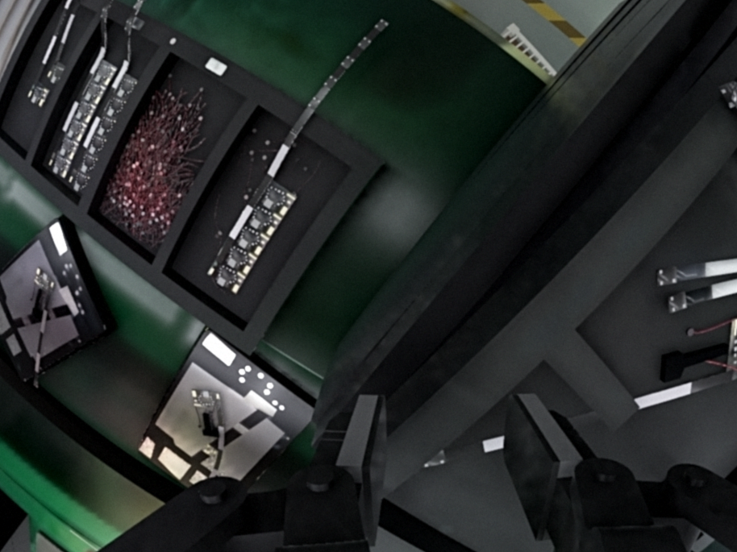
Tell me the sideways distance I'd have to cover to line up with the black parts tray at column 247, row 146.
Left: 16.0 centimetres.

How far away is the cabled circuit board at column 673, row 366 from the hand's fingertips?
Around 12.2 centimetres.

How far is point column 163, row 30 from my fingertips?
Around 41.9 centimetres.

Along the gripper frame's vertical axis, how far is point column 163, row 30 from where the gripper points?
Up: 26.4 centimetres.

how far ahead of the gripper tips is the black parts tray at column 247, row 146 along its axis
Around 25.5 centimetres.

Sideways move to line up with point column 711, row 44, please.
Right: 14.0 centimetres.

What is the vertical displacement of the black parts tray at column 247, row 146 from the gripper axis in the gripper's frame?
Up: 13.7 centimetres.

